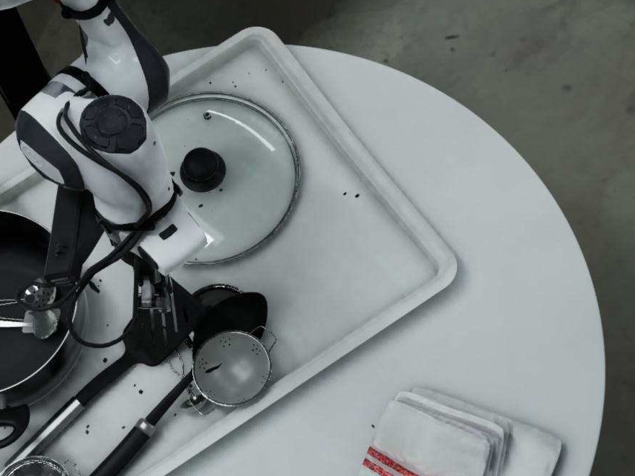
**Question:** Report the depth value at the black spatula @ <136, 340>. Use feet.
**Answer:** 7.4

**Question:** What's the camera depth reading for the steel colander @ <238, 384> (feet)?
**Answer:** 7.3

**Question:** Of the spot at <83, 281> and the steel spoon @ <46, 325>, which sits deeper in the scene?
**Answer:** steel spoon @ <46, 325>

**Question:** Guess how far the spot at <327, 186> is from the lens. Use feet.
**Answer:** 7.6

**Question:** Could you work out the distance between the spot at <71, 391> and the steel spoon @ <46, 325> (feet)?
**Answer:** 0.3

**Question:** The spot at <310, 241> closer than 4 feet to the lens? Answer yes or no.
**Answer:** No.

